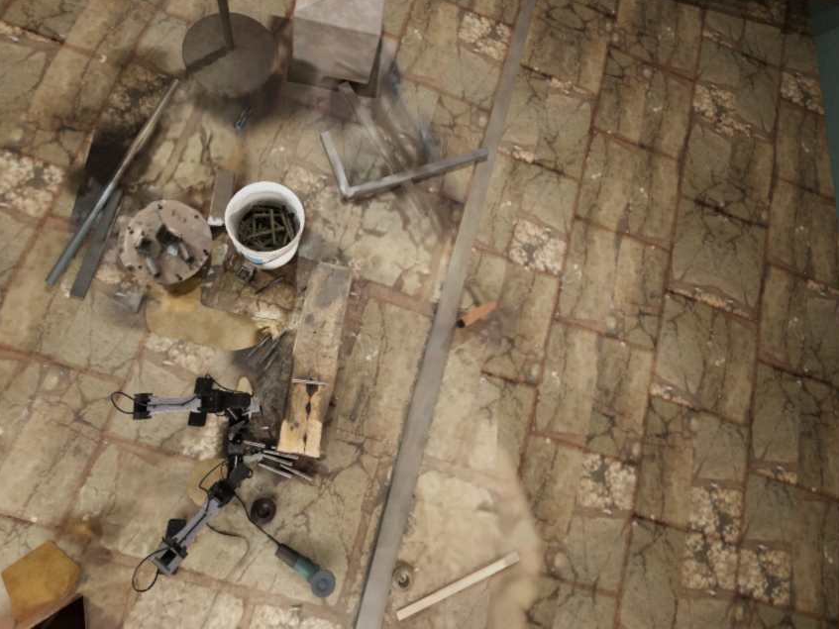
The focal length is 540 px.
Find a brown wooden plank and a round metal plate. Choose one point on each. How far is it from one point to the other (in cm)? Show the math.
Brown wooden plank: at (329, 336), depth ≈ 238.4 cm
Round metal plate: at (176, 235), depth ≈ 236.4 cm
Gap in the image plane ≈ 79.5 cm
Depth gap = 238.4 - 236.4 = 2.0 cm
Distance = √(gap in the image plane² + depth gap²) = √(79.5² + 2.0²) = 79.5 cm
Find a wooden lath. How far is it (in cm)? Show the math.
Position in the image: (435, 598)
Edges: (397, 615), (517, 555)
Apparent size = √((517 - 397)² + (615 - 555)²) = 134 px
True size ≈ 58.3 cm
Depth = focal length × true size / apparent size = 540 × 58.3 / 134 = 234.9 cm
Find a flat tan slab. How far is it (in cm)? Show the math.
Position in the image: (240, 331)
Edges: (146, 300), (285, 330)
Apparent size = √((285 - 146)² + (330 - 300)²) = 142 px
True size ≈ 61.6 cm
Depth = focal length × true size / apparent size = 540 × 61.6 / 142 = 234.3 cm
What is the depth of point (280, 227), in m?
2.35
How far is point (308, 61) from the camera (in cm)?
274.6
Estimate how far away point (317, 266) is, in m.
2.45
